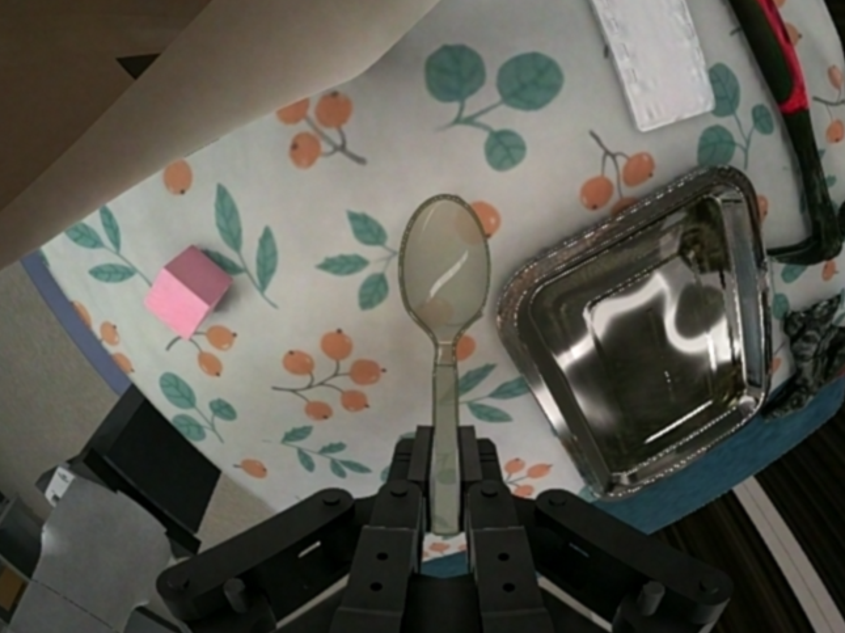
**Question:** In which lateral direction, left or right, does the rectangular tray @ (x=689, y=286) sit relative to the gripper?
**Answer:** right

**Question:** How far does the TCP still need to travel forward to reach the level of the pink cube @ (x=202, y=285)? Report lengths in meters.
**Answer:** 0.073

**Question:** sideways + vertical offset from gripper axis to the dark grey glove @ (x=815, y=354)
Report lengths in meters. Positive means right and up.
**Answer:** [0.339, -0.032]

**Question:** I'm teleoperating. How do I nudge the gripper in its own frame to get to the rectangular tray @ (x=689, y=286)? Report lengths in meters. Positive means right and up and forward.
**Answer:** [0.165, 0.039, 0.119]

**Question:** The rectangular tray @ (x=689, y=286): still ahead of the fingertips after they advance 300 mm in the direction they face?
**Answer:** No

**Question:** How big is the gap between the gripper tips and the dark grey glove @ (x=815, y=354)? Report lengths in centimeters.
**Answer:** 36.6

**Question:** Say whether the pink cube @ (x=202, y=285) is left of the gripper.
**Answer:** Yes

